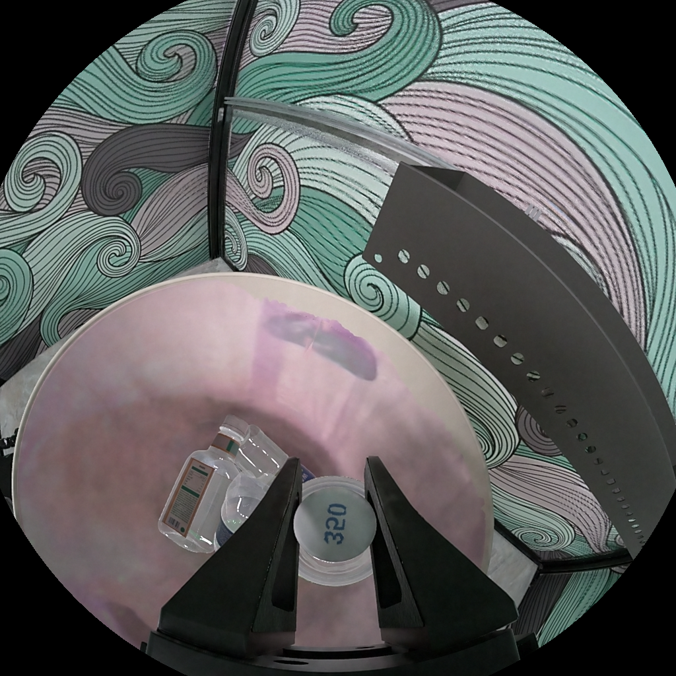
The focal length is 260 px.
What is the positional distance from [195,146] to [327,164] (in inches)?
12.84

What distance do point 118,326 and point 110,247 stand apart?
18.17 inches

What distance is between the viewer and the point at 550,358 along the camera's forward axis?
0.090 meters

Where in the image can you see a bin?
(358, 323)

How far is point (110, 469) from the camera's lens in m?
0.122

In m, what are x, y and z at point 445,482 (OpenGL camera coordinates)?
(0.069, -0.093, -0.135)

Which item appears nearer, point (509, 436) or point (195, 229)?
point (509, 436)

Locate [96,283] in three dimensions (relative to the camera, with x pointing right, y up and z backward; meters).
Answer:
(-0.541, 0.122, -0.380)

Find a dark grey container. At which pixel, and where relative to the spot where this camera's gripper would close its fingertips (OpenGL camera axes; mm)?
[577, 358], offset (110, 42, 15)

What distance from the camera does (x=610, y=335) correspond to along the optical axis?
122 millimetres

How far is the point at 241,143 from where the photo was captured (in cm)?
36.6

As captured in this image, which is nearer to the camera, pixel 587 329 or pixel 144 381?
pixel 587 329

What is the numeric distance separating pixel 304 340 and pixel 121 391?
0.489ft

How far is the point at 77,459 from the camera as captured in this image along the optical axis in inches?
3.52

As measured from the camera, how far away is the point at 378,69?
167mm

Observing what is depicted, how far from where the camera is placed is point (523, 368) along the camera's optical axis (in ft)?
0.338

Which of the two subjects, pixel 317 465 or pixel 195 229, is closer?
pixel 317 465

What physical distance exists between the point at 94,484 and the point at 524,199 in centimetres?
41.8

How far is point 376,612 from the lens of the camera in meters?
0.097
